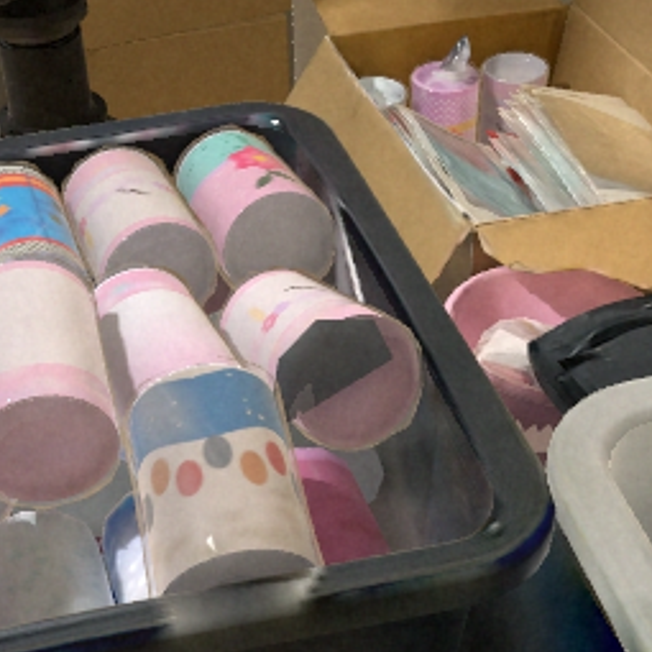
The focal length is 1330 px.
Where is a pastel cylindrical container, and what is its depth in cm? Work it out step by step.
Pixel: (16, 336)
Endpoints: (28, 253), (47, 508)
Size in pixels = sqrt((47 - 28)^2 + (508 - 253)^2) = 256 px
Physical size ≈ 12.7 cm
Depth = focal length * physical size / size in pixels = 1330 * 12.7 / 256 = 66.0 cm
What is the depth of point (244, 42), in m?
2.59
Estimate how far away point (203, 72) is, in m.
2.62
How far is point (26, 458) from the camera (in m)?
0.62
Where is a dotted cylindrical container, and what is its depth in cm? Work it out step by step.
Pixel: (249, 517)
Endpoints: (133, 486), (296, 459)
Size in pixels = sqrt((296 - 133)^2 + (486 - 459)^2) = 165 px
Physical size ≈ 7.2 cm
Depth = focal length * physical size / size in pixels = 1330 * 7.2 / 165 = 58.0 cm
